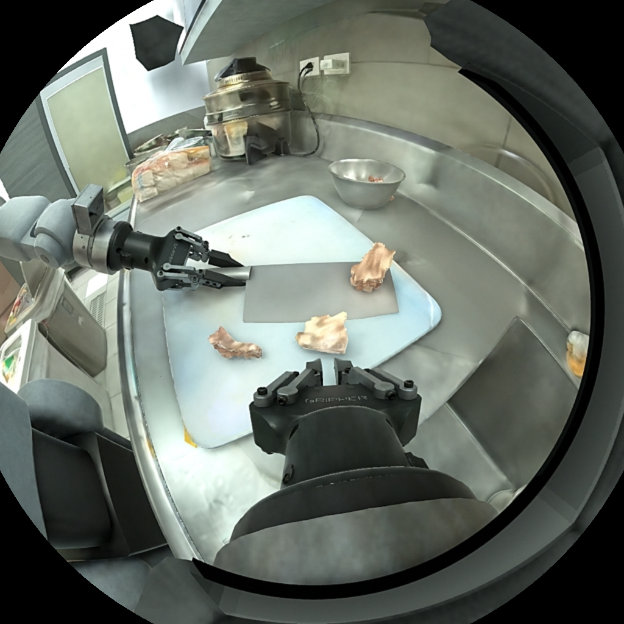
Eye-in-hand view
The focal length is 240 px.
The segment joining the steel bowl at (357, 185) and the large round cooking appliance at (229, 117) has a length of 22.6 inches.
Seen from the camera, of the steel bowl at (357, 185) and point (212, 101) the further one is point (212, 101).
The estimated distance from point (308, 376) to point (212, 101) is 36.1 inches.
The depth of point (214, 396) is 9.4 inches.
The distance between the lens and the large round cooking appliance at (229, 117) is 23.3 inches.
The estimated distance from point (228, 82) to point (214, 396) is 36.7 inches.
